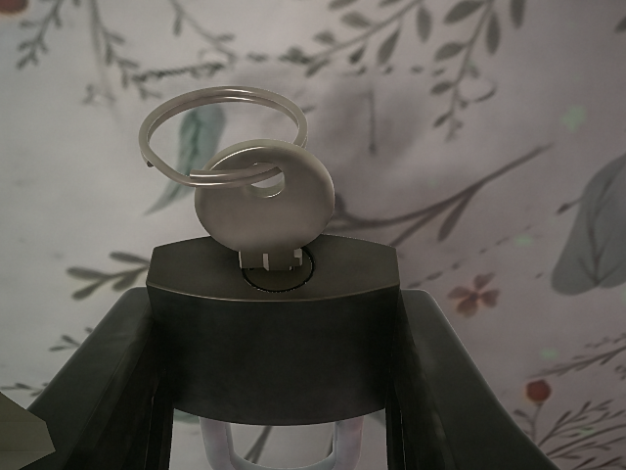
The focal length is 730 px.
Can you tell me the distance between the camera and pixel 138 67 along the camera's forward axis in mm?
108

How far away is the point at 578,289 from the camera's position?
148 mm

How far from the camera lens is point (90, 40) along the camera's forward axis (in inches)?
4.11

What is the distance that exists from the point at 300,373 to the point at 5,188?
0.06m

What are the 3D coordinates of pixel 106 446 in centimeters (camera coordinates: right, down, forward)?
(-2.1, 2.2, 7.6)

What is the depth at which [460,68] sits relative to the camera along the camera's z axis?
0.370 ft

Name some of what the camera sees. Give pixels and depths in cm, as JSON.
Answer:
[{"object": "silver key", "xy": [279, 229], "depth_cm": 8.9}, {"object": "black padlock", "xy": [267, 365], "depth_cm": 9.9}]

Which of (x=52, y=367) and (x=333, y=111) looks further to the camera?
(x=52, y=367)

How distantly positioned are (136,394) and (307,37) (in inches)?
2.19

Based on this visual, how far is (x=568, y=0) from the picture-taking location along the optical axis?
0.11 m

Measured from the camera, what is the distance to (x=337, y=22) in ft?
0.35

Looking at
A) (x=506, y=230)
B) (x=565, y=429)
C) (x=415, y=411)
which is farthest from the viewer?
(x=565, y=429)

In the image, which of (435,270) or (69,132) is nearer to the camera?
(69,132)

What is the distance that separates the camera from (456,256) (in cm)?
13.8

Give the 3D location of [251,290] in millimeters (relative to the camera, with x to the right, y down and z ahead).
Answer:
(-8, 7, 91)

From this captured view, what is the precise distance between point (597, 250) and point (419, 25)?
6.1cm

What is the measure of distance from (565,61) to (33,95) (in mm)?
81

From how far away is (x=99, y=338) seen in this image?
9.2 centimetres
